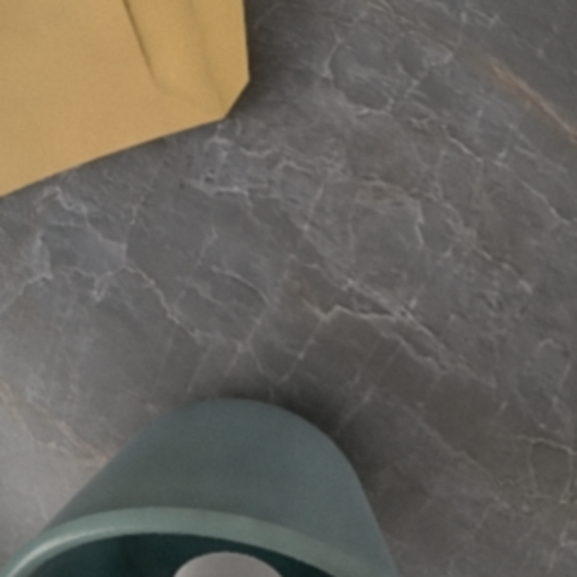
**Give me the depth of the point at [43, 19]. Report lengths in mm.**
124

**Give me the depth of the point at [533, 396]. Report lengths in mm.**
127

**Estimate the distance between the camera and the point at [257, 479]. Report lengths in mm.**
65

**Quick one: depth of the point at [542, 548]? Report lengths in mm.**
125

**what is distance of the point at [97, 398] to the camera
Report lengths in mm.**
123

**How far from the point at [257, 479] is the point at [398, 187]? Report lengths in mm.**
92

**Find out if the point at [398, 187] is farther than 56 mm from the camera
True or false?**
True

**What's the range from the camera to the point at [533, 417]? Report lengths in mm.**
126

